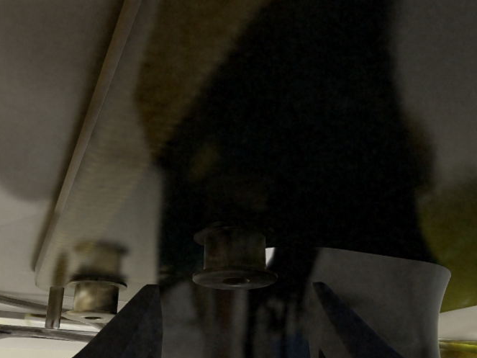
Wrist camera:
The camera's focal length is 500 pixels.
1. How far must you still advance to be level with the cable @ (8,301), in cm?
The cable @ (8,301) is 8.3 cm ahead.
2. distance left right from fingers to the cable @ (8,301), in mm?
Best guess: 103 mm to the left.
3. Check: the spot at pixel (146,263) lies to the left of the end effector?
Yes
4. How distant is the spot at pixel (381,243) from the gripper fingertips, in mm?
45 mm from the fingertips.
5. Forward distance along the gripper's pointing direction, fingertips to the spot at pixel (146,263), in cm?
I'd say 3.3 cm.
